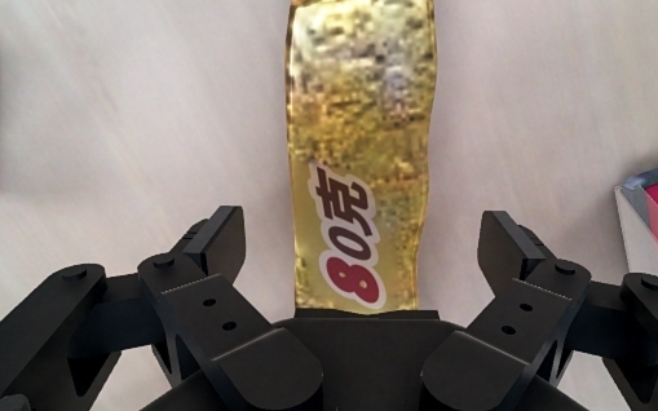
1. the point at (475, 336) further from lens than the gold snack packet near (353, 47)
No.
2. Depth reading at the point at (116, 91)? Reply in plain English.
About 0.204 m from the camera.
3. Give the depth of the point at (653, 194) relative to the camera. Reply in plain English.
Looks like 0.197 m.
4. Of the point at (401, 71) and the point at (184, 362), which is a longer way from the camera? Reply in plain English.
The more distant is the point at (401, 71).
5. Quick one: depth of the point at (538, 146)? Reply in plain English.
The point at (538, 146) sits about 0.201 m away.
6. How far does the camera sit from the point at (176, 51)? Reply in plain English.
Its depth is about 0.196 m.
